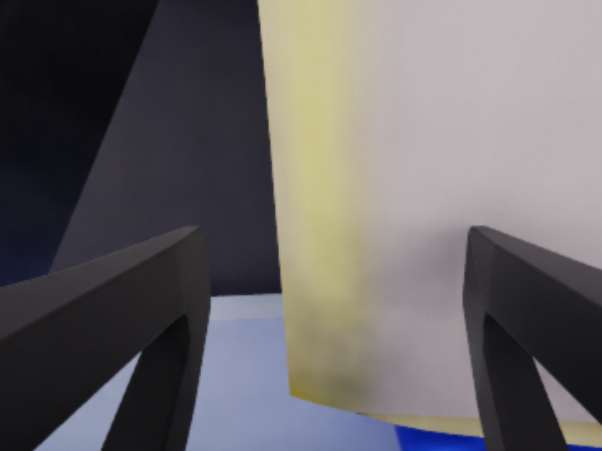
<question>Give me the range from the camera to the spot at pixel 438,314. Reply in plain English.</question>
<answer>The spot at pixel 438,314 lies at roughly 12.3 centimeters from the camera.</answer>
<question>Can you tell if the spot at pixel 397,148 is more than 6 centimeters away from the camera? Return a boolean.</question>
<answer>True</answer>
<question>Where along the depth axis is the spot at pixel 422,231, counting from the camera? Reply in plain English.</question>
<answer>The camera sees the spot at pixel 422,231 at a depth of 10.8 centimeters.</answer>
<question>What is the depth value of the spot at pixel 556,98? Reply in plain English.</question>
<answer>The camera sees the spot at pixel 556,98 at a depth of 8.7 centimeters.</answer>
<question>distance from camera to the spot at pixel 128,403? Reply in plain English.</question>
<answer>Relative to the camera, the spot at pixel 128,403 sits at a depth of 9.0 centimeters.</answer>
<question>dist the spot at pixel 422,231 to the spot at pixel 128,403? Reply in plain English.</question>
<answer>Measured in 3D, the distance from the spot at pixel 422,231 to the spot at pixel 128,403 is 5.0 centimeters.</answer>
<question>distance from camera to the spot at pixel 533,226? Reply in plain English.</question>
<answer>From the viewpoint of this photo, the spot at pixel 533,226 is 10.4 centimeters away.</answer>
